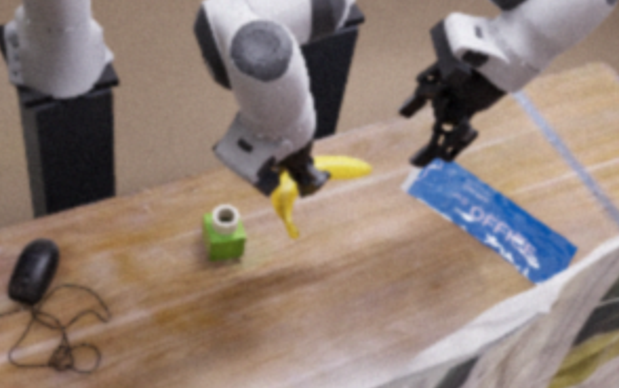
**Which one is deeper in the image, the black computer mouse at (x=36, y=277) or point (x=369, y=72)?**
Point (x=369, y=72).

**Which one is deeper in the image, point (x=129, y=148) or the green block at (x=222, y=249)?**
Point (x=129, y=148).

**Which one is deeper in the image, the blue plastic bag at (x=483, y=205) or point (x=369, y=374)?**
The blue plastic bag at (x=483, y=205).

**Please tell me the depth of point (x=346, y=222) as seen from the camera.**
1.54 m.

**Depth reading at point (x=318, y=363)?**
1.38 m.

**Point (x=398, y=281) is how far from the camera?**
1.49 m.

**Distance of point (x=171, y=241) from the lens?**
1.47 m.

